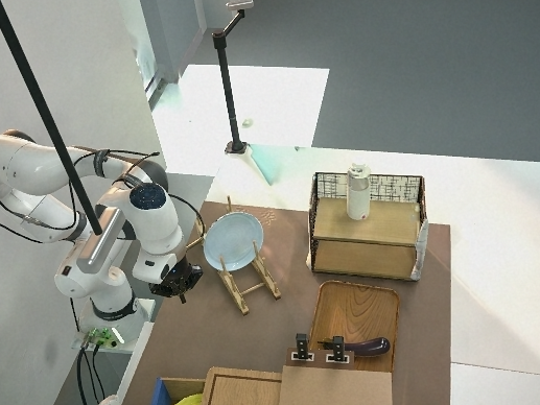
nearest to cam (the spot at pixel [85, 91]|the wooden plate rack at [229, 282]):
the wooden plate rack at [229, 282]
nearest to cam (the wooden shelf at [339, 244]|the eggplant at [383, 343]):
the eggplant
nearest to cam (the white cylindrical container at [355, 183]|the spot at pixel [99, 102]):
the white cylindrical container at [355, 183]
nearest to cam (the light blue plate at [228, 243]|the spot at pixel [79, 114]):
the light blue plate at [228, 243]
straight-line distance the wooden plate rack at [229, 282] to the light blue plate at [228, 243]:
0.4 feet
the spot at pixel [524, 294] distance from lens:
5.3 feet
